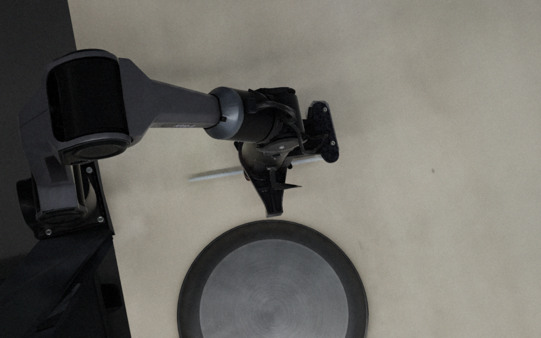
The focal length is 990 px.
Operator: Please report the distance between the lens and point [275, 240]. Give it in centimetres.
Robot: 135 cm, roughly.
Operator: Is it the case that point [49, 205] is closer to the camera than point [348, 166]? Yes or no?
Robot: yes
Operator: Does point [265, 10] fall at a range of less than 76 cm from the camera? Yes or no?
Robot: no
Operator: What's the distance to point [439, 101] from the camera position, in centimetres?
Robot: Approximately 144 cm.
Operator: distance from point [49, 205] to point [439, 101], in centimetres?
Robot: Roughly 59 cm.
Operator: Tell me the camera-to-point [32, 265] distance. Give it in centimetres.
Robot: It's roughly 134 cm from the lens.
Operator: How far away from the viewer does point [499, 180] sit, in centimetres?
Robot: Approximately 141 cm.
